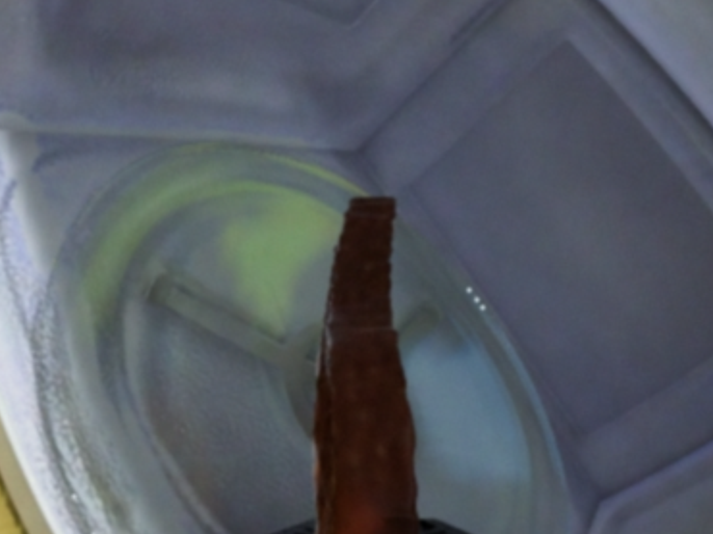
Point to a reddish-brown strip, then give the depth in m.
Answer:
(369, 479), 0.085 m

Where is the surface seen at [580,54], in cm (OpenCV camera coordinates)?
(12.4, -11.5, 27.0)

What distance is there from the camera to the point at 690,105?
23.8cm

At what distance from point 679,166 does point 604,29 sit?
0.278 ft

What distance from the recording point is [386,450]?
8.7cm

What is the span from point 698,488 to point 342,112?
0.935 ft

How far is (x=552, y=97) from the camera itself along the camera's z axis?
0.284m

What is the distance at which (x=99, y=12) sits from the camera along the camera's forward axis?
0.173 meters

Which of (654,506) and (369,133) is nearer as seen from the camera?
(654,506)

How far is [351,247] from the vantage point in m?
0.137

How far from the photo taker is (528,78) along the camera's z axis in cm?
29.0

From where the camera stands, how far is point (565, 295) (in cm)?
29.7

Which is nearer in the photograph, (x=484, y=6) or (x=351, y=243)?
(x=351, y=243)

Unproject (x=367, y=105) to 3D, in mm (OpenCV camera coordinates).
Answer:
(6, -96, 320)

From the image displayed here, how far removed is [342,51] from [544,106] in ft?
0.385

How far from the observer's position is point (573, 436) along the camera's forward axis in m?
0.302

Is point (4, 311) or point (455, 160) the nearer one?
point (4, 311)

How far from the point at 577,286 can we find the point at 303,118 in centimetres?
17.8
